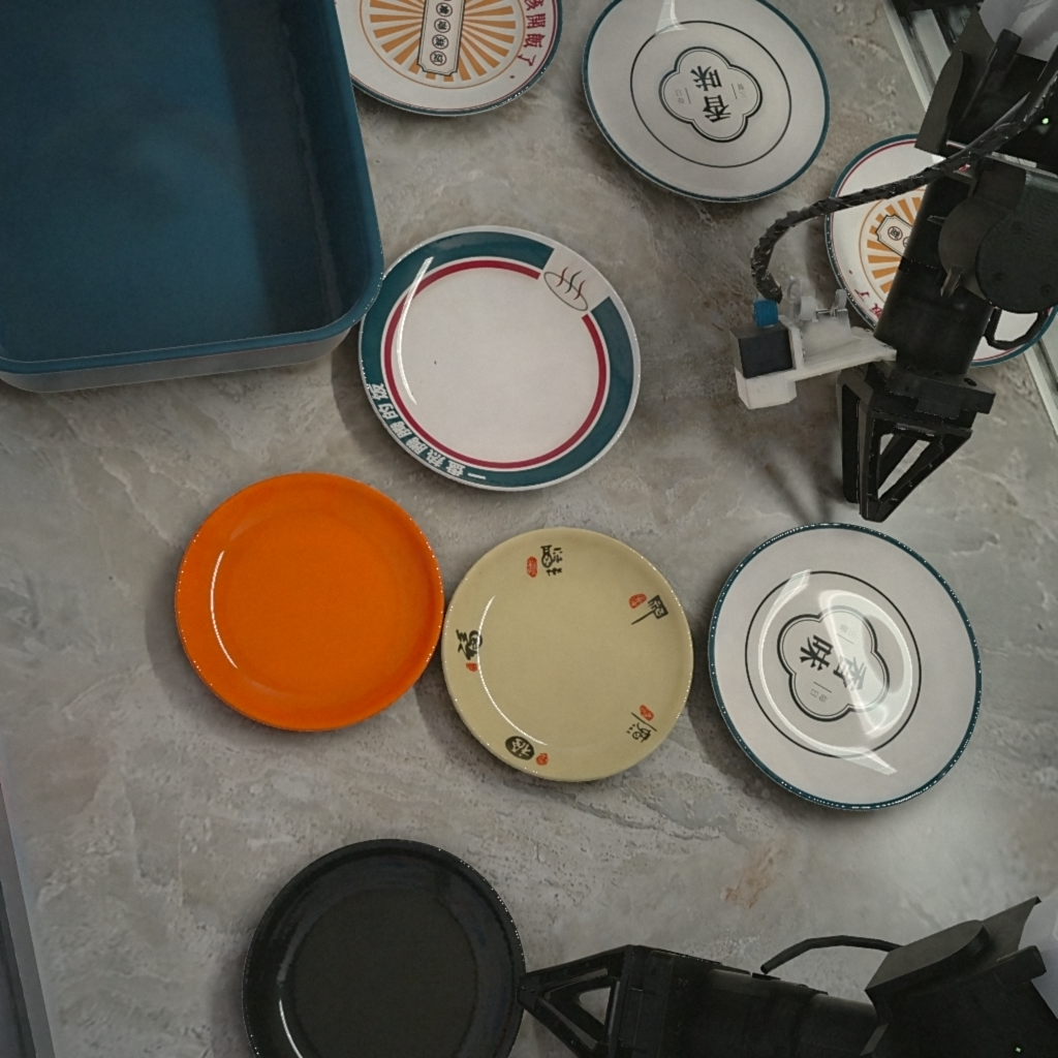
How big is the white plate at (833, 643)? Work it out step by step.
Physical size ~ 17.8 cm
Edges: (845, 524), (845, 809)
Apparent size = 809 - 524 = 285 px
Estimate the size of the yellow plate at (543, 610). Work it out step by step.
Physical size ~ 15.2 cm
Edges: (475, 563), (658, 745)
Apparent size = sqrt((658 - 475)**2 + (745 - 563)**2) = 258 px
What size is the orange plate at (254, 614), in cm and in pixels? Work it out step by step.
Physical size ~ 15.2 cm
Edges: (175, 601), (444, 601)
Apparent size = 444 - 175 = 269 px
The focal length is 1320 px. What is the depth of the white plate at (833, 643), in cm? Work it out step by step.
Distance = focal length * physical size / apparent size = 1320 * 17.8 / 285 = 82.4 cm
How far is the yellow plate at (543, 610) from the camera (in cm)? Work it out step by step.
Distance = focal length * physical size / apparent size = 1320 * 15.2 / 258 = 77.8 cm
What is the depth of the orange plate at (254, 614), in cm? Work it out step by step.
Distance = focal length * physical size / apparent size = 1320 * 15.2 / 269 = 74.6 cm
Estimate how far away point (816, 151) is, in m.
0.911
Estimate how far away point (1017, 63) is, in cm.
70.4
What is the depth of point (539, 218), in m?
0.876
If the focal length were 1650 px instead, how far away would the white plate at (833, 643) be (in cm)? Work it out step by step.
Distance = focal length * physical size / apparent size = 1650 * 17.8 / 285 = 103.1 cm
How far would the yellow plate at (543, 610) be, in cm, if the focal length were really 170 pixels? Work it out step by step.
Distance = focal length * physical size / apparent size = 170 * 15.2 / 258 = 10.0 cm
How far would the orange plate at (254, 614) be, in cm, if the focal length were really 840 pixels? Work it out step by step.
Distance = focal length * physical size / apparent size = 840 * 15.2 / 269 = 47.5 cm
